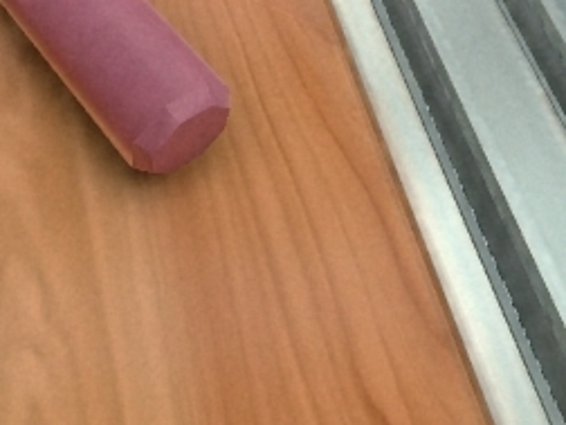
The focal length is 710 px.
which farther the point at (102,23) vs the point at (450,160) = point at (450,160)
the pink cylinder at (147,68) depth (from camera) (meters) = 0.137
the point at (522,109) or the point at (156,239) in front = point at (156,239)
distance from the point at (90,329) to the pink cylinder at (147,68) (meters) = 0.052
